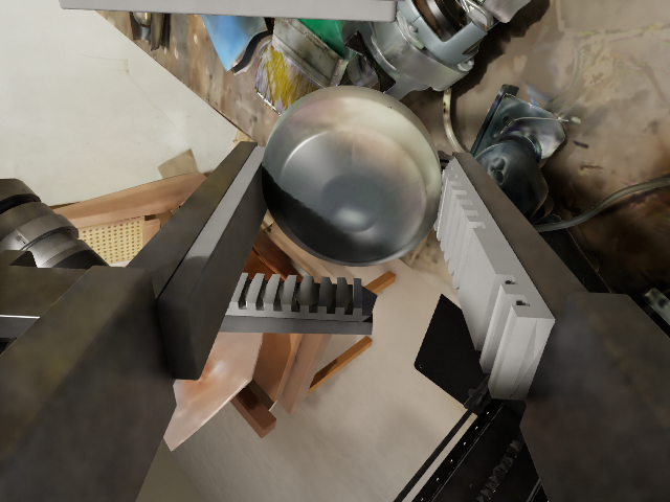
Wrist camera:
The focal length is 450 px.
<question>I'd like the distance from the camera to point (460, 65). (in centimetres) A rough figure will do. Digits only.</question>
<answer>28</answer>
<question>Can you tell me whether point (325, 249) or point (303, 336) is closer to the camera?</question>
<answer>point (325, 249)</answer>
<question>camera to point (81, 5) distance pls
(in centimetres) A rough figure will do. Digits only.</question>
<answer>7</answer>
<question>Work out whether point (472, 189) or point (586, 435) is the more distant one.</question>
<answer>point (472, 189)</answer>
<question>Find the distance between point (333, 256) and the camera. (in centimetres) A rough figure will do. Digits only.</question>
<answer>9</answer>
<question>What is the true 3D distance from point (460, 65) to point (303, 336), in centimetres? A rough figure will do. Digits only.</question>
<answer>90</answer>
